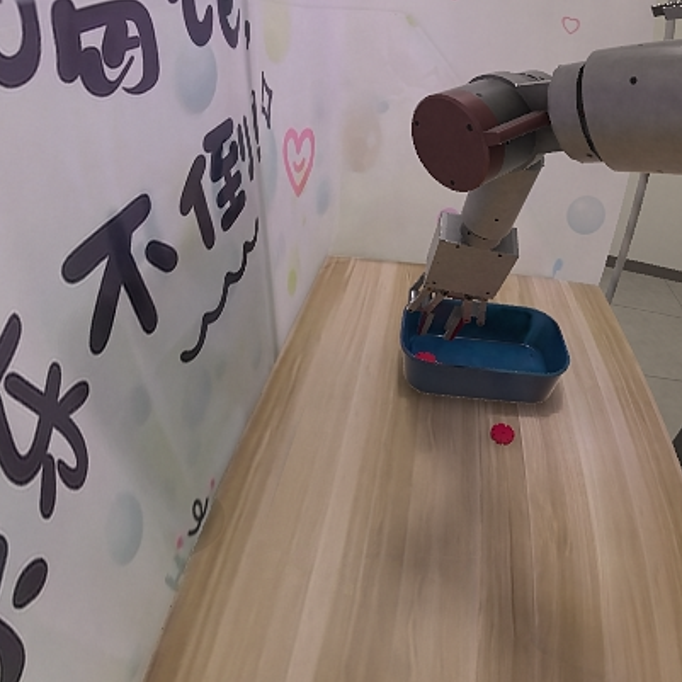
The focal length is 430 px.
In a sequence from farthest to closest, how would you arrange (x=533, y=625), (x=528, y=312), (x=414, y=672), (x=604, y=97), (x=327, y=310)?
(x=327, y=310) > (x=528, y=312) > (x=533, y=625) > (x=414, y=672) > (x=604, y=97)

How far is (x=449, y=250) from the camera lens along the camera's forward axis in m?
0.41

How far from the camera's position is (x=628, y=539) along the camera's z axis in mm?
384

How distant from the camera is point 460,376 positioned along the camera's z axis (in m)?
0.55

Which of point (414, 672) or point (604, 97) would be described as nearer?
point (604, 97)

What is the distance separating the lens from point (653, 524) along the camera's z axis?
0.39 metres

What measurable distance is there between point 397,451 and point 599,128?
424mm

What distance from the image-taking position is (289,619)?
353 millimetres

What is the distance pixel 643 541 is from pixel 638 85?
1.554 feet

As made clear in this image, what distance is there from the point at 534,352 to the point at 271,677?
58.0cm

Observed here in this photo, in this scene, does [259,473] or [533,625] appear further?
[259,473]

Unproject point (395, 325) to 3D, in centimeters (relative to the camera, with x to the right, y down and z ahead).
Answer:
(9.0, -2.5, 71.7)

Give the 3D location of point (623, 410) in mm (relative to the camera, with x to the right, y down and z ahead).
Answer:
(415, 104, 541)

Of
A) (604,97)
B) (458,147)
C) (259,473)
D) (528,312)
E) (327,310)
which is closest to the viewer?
(604,97)

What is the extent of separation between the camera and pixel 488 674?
0.30 metres

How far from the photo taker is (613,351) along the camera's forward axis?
2.127 feet

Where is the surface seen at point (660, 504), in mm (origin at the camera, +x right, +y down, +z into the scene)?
(397, 205, 412)

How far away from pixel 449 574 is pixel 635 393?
1.385 feet

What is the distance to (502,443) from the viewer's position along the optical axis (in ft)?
1.68

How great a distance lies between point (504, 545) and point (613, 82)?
1.400 feet

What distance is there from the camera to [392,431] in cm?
54.0

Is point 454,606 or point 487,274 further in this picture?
point 487,274

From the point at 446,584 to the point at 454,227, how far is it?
13.97 inches
